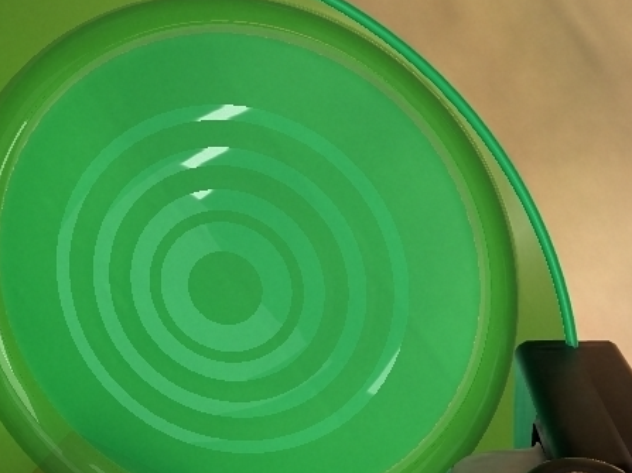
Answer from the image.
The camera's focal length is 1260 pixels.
measured depth of the spot at pixel (618,396) (centimetres) = 14.3
farther target (the spot at pixel (618,379), the spot at pixel (522,55)) = spot at pixel (522,55)
closer: the spot at pixel (628,377) or the spot at pixel (546,222) = spot at pixel (628,377)
the spot at pixel (526,33) range from camera (centimetres) = 22.4
the spot at pixel (628,206) distance to camera (centimetres) = 23.0
line length the spot at pixel (618,379) to the spot at pixel (618,396) (centimetres) = 0.5
